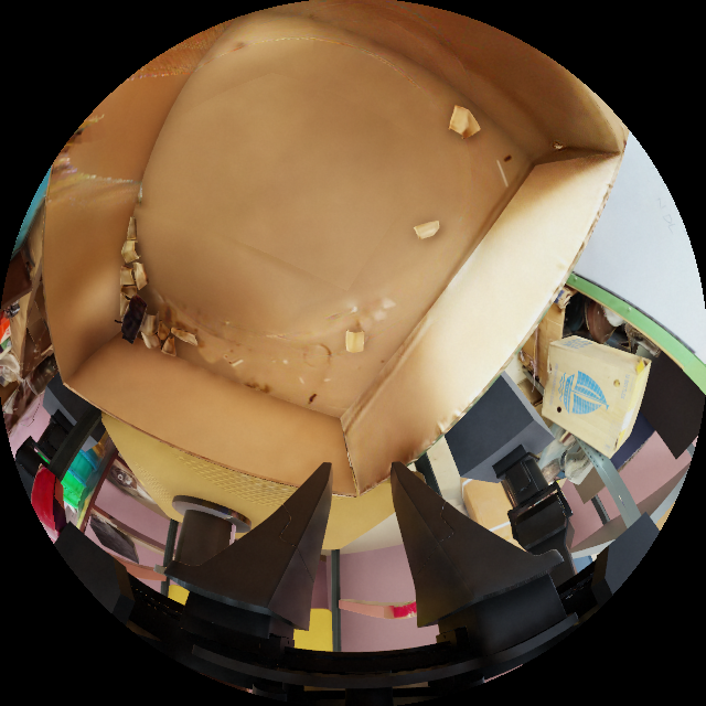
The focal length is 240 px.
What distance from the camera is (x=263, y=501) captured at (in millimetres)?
287

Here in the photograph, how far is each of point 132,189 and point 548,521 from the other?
48.6 cm

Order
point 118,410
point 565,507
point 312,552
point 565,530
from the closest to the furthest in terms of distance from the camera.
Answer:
point 312,552, point 118,410, point 565,530, point 565,507

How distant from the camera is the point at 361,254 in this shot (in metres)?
0.13

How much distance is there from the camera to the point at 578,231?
0.208 ft

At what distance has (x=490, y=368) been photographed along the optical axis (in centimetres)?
9.8

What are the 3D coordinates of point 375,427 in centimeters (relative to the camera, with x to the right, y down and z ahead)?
(1.5, 5.0, 15.9)

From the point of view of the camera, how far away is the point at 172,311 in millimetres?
136

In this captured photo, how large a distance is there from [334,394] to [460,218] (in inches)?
5.94

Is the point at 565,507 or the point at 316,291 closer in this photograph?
the point at 316,291

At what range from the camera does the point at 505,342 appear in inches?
3.68

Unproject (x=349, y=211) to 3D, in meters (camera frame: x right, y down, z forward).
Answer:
(-0.002, -0.076, 0.116)

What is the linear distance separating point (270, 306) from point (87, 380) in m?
0.14

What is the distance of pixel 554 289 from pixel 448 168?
0.09 meters

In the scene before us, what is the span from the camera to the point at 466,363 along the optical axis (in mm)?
112

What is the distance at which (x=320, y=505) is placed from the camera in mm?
71

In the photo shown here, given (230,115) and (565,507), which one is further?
(565,507)
